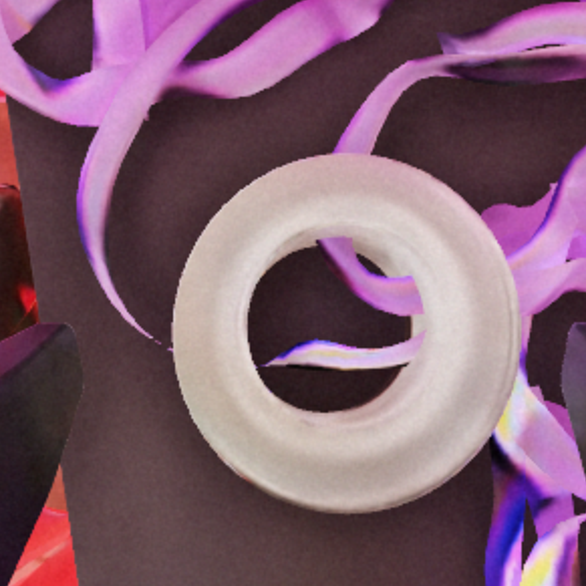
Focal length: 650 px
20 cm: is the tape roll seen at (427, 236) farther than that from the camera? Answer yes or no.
no
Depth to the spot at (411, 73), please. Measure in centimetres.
About 10.5 cm from the camera.
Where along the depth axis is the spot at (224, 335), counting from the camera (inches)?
Estimated at 3.6 in.
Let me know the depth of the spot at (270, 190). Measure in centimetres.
I'd say 9.3 cm.
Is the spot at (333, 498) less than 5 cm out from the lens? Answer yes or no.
no
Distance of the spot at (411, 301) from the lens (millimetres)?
It's roughly 98 mm from the lens.
